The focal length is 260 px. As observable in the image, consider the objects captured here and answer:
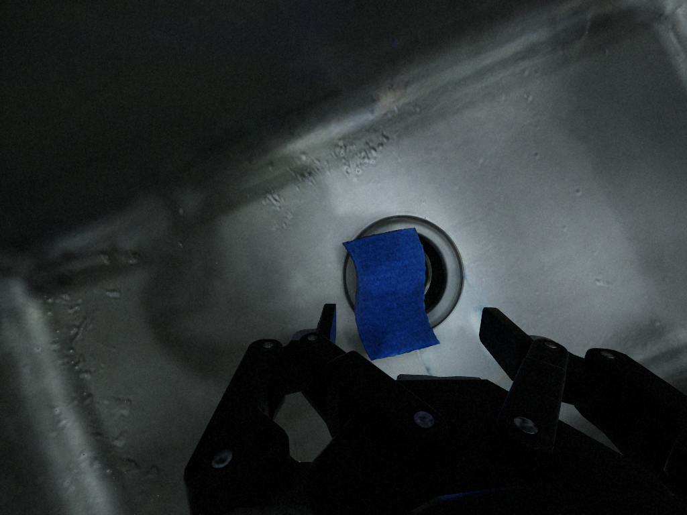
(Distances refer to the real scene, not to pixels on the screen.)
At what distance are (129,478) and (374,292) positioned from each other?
0.294m

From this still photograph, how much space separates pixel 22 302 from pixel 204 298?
6.60 inches

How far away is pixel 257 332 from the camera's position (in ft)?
0.841

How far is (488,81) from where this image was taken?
0.251m

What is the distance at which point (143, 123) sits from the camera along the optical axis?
19.4cm

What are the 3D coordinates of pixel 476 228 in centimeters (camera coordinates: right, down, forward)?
(13.1, -2.9, 25.7)

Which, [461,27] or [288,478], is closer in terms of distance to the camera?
[288,478]

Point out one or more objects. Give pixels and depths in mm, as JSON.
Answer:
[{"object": "blue sponge cloth", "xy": [388, 253], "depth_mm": 242}]

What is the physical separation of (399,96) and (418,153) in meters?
0.055

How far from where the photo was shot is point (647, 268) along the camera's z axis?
24.7 cm

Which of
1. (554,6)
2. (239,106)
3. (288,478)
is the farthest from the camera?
(554,6)

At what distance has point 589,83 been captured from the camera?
251 millimetres

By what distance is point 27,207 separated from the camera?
0.223 meters

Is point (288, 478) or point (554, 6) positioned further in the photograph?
point (554, 6)

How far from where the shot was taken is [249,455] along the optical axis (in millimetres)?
63

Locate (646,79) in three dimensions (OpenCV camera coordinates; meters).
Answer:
(0.289, -0.170, 0.249)

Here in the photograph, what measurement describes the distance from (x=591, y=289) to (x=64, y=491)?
0.515 m

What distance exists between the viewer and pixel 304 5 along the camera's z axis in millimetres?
161
